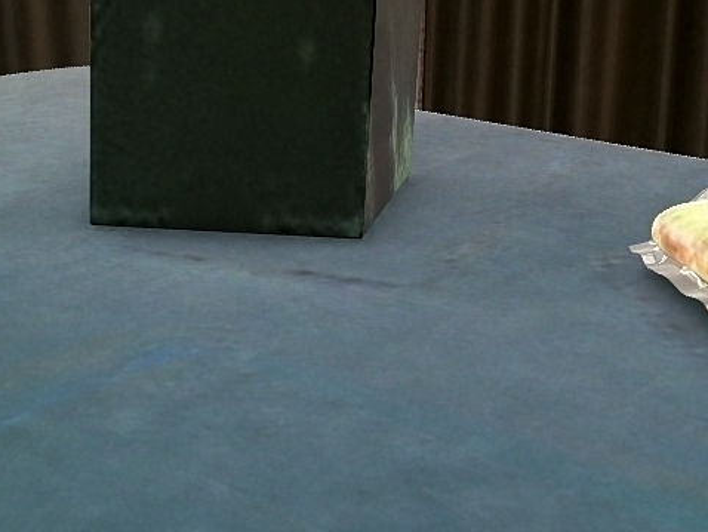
Q1. Need depth of the surface at (x=443, y=154) from the camera.
A1. The surface at (x=443, y=154) sits about 0.525 m away.

Q2. Which of the surface at (x=390, y=528) and the surface at (x=179, y=104) is at the greater distance from the camera?
A2. The surface at (x=179, y=104) is further.

Q3. The surface at (x=83, y=30) vs the surface at (x=689, y=399): is the first one nearer the camera?
A3. no

Q4. depth of the surface at (x=699, y=205)
A4. Approximately 0.352 m.

Q5. What distance is the surface at (x=579, y=316) from the camera at?
A5. Roughly 0.335 m from the viewpoint.

Q6. From the surface at (x=390, y=528), how far is the surface at (x=83, y=30)?
A6. Approximately 0.832 m.

Q7. Tell me how far it is between the surface at (x=579, y=316) and the surface at (x=689, y=399).
A7. ~0.058 m

